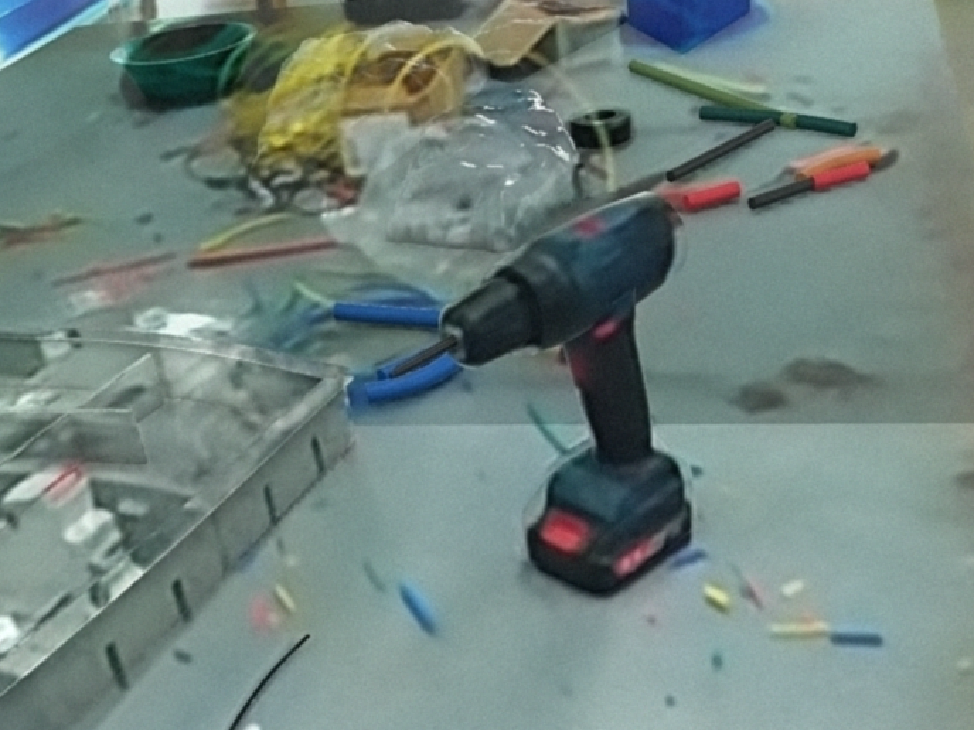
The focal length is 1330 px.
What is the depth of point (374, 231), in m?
1.356
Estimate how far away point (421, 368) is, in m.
1.051
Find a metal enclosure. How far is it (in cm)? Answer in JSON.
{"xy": [119, 470], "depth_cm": 96.9}
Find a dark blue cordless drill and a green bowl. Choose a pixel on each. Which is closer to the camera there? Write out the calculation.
Dark blue cordless drill: at (525, 314), depth ≈ 71.2 cm
Green bowl: at (162, 68), depth ≈ 185.2 cm
Compare the depths: 71.2 < 185.2
Closer: dark blue cordless drill
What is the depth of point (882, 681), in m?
0.705
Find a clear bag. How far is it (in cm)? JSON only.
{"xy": [518, 149], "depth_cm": 133.4}
